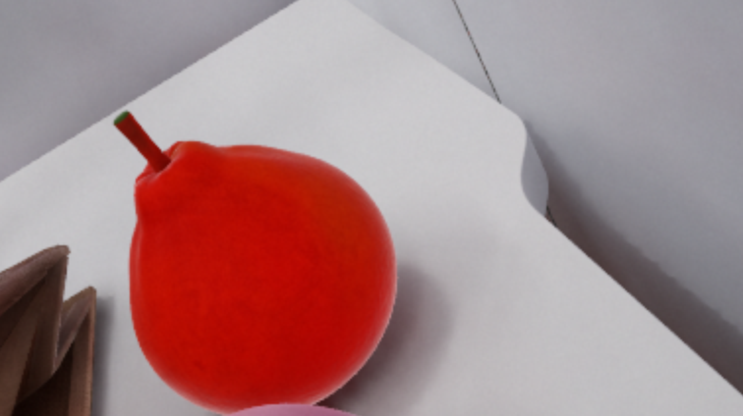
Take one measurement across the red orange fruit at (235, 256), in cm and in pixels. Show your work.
Real size ~ 7.7 cm
Opposite edges: (127, 266), (392, 244)
Size in pixels = sqrt((392 - 127)**2 + (266 - 244)**2) = 266 px
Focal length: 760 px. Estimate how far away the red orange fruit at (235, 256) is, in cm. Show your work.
Depth = focal length * real size / size in pixels = 760 * 7.7 / 266 = 22.0 cm
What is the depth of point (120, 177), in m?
0.517
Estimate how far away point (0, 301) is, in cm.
34.7
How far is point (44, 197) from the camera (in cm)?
57.5
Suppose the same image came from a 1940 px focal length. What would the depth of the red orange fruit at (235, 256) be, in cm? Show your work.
Depth = focal length * real size / size in pixels = 1940 * 7.7 / 266 = 56.2 cm
